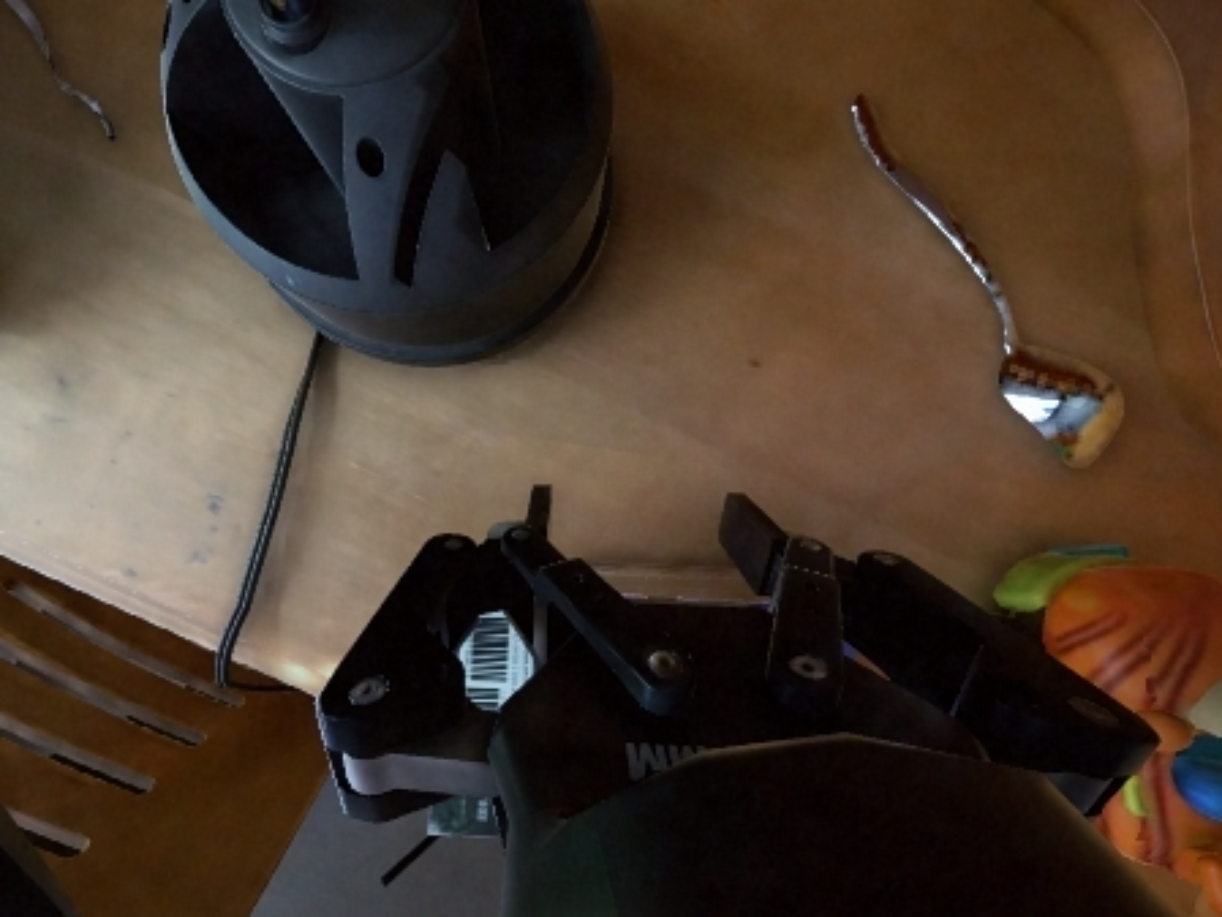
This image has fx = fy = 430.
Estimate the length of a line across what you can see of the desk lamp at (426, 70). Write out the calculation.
Real size ≈ 14.8 cm
Edges: (163, 84), (609, 62)
Size in pixels = sqrt((609 - 163)^2 + (84 - 62)^2) = 447 px
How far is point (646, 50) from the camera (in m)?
0.209
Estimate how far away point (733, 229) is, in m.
0.208
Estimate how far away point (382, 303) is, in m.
0.151
